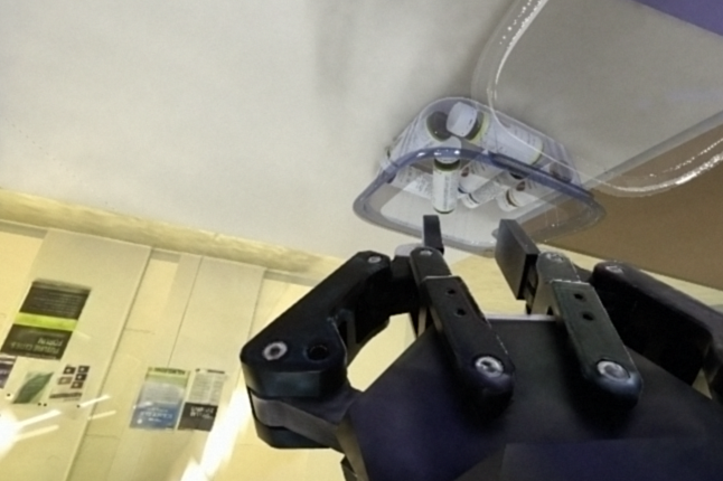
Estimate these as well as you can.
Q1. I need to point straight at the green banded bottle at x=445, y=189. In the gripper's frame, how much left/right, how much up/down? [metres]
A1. right by 0.006 meters, then down by 0.023 meters

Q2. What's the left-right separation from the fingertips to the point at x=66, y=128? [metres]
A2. left by 0.385 meters

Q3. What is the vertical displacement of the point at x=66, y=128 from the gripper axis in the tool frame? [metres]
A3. up by 0.019 meters

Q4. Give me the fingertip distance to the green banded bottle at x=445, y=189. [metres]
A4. 0.146 meters

